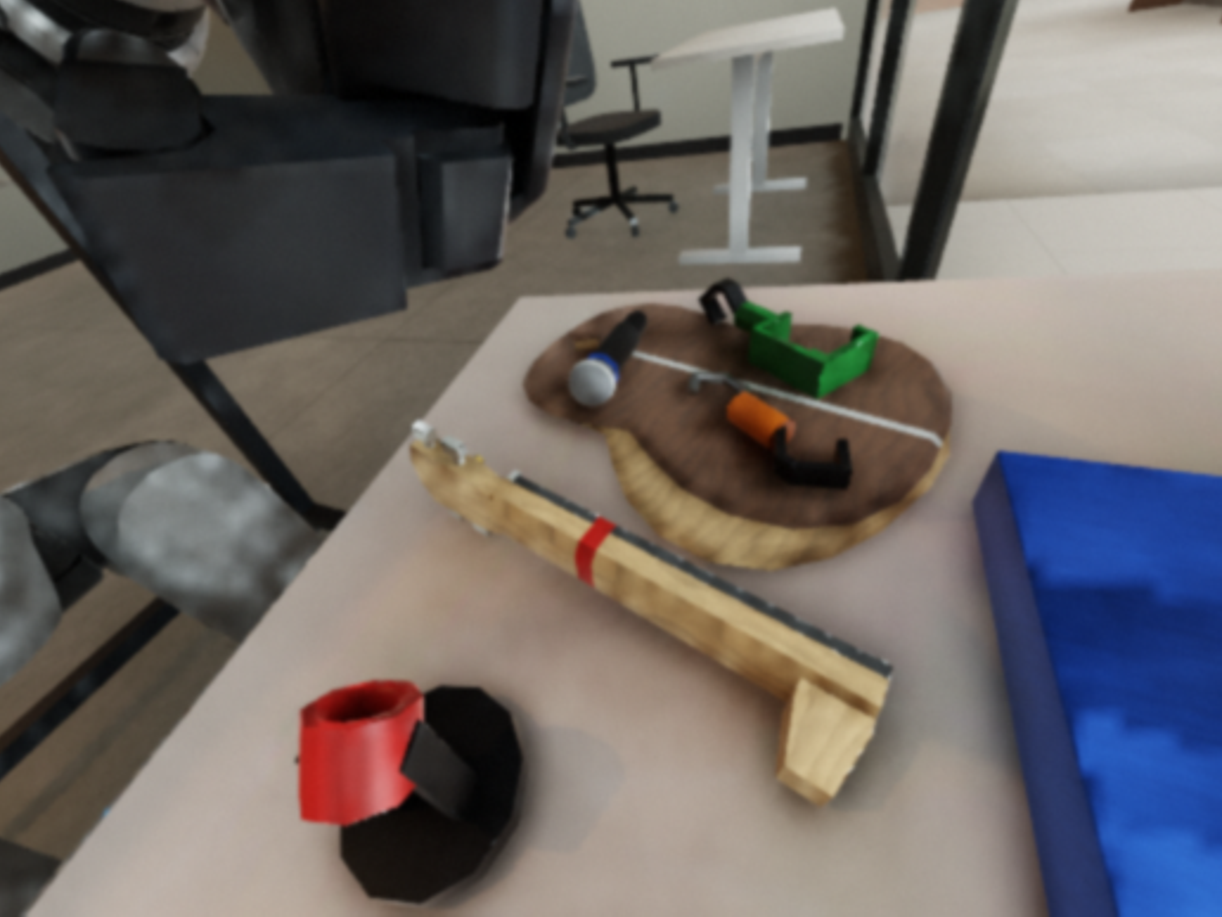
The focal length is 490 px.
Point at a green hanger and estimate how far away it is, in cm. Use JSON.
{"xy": [856, 361], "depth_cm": 20.4}
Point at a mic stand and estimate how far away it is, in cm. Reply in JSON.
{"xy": [460, 787], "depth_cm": 11.1}
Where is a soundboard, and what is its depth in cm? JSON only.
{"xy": [756, 539], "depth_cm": 16.1}
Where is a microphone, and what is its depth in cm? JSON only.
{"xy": [595, 385], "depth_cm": 21.1}
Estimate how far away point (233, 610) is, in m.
0.355
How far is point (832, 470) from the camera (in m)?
0.160
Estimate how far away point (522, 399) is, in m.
0.252
